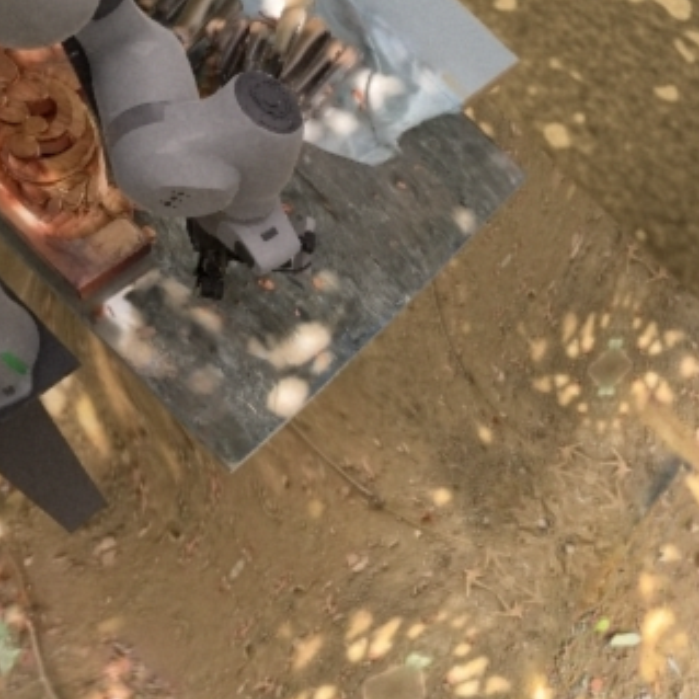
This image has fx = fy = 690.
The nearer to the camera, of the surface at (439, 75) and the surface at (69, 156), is the surface at (69, 156).
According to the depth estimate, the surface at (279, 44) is 117.9cm from the camera.
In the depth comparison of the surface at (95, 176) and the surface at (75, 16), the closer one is the surface at (75, 16).
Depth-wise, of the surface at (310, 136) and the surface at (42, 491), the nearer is the surface at (310, 136).
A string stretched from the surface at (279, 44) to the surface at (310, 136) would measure 16.2cm.
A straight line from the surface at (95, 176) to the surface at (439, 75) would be 62.6cm long.
